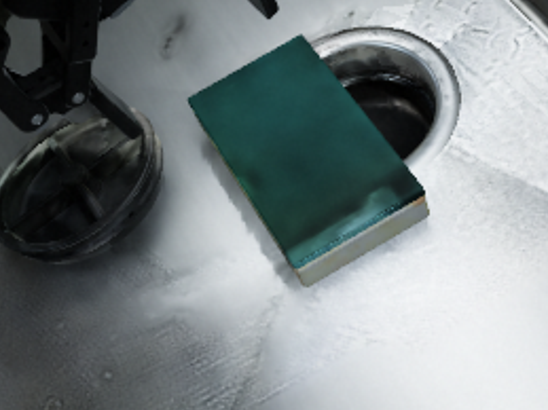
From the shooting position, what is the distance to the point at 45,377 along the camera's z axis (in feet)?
1.81

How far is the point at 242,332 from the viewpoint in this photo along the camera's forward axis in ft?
1.77

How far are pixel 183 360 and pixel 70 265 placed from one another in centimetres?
9.0

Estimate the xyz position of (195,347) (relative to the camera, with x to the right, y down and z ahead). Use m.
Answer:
(-0.038, 0.069, 0.541)

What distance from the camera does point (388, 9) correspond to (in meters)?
0.63

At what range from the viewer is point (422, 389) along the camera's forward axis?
0.50 metres

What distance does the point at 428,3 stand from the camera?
2.040ft

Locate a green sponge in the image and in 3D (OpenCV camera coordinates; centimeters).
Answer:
[331,220], at (2.7, 0.7, 52.3)

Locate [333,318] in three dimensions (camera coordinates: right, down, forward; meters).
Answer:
(0.028, 0.054, 0.531)

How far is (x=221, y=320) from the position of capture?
1.793 feet

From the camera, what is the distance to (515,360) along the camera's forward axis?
19.43 inches

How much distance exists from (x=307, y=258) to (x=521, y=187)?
11.3cm

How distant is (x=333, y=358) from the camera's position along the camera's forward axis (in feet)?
1.70

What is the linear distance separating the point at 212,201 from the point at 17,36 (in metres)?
0.20

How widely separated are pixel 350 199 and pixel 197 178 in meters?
0.11

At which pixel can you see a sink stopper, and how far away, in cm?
(77, 212), 58.9 cm
